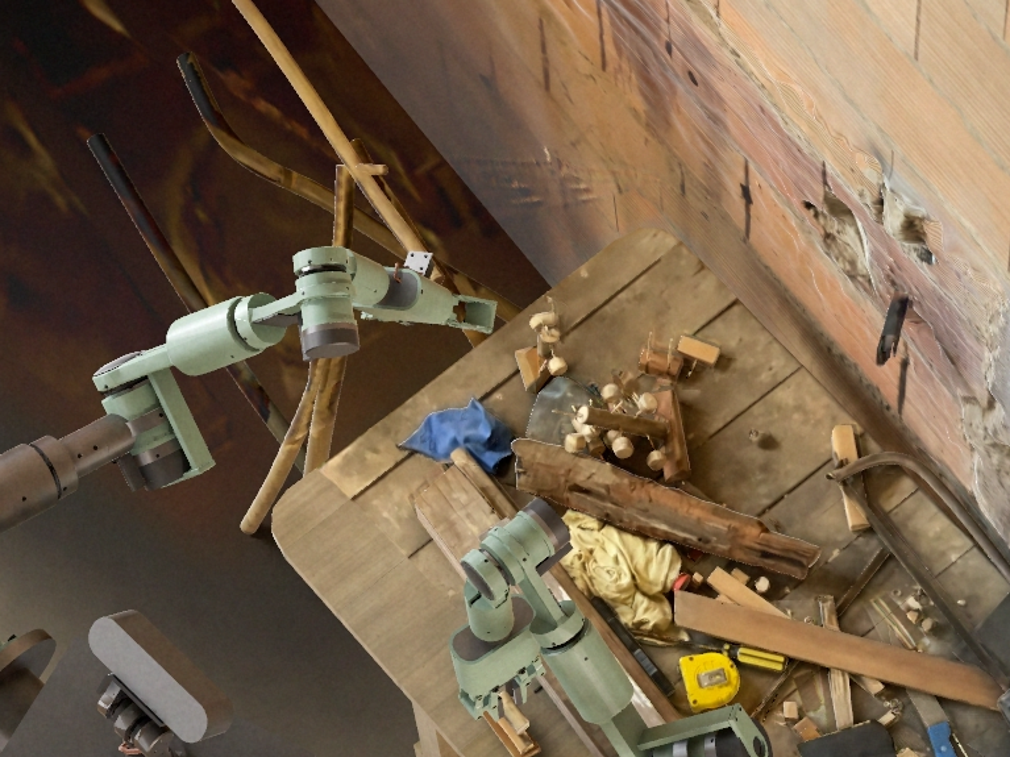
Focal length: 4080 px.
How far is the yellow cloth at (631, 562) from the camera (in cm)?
465.6
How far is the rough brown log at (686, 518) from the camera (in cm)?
459.8
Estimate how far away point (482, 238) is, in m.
5.744
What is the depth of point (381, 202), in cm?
471.7
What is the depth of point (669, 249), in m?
4.752
